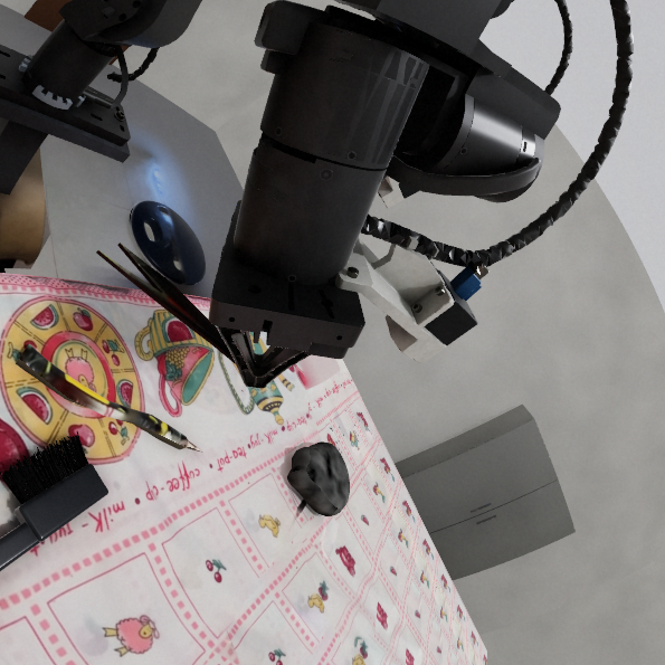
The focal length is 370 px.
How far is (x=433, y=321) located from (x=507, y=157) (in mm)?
97

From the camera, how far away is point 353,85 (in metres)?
0.106

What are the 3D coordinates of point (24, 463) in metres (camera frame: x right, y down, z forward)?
(-0.138, 0.056, 0.119)

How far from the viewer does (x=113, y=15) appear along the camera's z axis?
0.159m

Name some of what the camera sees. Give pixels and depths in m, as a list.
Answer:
- dark tweezers [180,304]: 0.196 m
- black cleaning brush [62,487]: 0.128 m

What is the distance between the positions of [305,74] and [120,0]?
0.655 feet

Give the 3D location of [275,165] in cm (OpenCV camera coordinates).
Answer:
(-2.1, -6.3, 13.0)

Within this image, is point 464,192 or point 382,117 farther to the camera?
point 464,192

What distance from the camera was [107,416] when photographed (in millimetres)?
181

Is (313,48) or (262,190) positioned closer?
(313,48)

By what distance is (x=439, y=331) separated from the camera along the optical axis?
20.8 centimetres

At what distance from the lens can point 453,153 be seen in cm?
13.7

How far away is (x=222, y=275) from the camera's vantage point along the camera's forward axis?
14.9 centimetres

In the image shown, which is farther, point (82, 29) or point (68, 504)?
point (82, 29)

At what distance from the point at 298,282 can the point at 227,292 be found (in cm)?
3.3

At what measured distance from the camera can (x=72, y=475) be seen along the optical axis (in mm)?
137

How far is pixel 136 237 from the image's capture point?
59.41 inches

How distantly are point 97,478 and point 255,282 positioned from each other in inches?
4.91
